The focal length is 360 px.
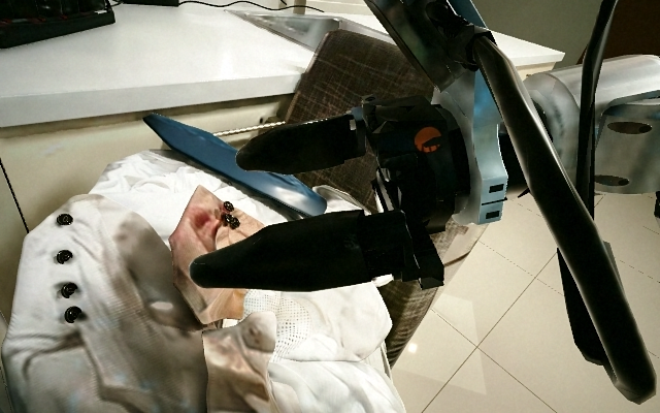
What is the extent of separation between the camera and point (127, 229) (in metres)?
0.30

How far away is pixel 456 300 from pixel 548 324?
370 mm

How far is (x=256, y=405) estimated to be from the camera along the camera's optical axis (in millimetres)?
201

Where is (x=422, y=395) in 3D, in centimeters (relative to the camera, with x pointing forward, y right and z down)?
(108.5, 27.9, 57.2)

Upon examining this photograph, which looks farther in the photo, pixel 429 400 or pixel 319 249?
pixel 429 400

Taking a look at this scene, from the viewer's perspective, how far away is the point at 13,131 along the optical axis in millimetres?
434

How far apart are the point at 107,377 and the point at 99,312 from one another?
4.5 cm

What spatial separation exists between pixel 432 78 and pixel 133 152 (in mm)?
541

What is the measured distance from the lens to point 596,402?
1179 millimetres

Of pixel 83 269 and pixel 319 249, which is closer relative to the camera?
pixel 319 249

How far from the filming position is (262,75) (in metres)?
0.62

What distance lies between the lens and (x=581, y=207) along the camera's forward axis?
0.05 m

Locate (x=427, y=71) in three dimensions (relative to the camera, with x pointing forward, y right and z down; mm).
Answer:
(126, 34, -47)

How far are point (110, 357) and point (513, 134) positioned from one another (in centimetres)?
25.0

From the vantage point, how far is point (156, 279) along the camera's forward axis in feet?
0.88

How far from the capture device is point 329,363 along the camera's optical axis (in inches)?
11.86

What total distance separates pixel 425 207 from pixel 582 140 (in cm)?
6.1

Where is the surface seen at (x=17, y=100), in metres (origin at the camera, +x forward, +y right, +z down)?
(0.409, -0.357, -0.120)

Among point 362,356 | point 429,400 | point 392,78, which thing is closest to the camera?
point 362,356

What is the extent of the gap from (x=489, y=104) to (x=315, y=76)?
0.57 meters

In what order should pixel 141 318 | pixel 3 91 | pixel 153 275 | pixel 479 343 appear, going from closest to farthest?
pixel 141 318 → pixel 153 275 → pixel 3 91 → pixel 479 343

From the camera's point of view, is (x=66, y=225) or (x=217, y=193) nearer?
(x=66, y=225)

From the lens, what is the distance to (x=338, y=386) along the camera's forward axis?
27.7 cm
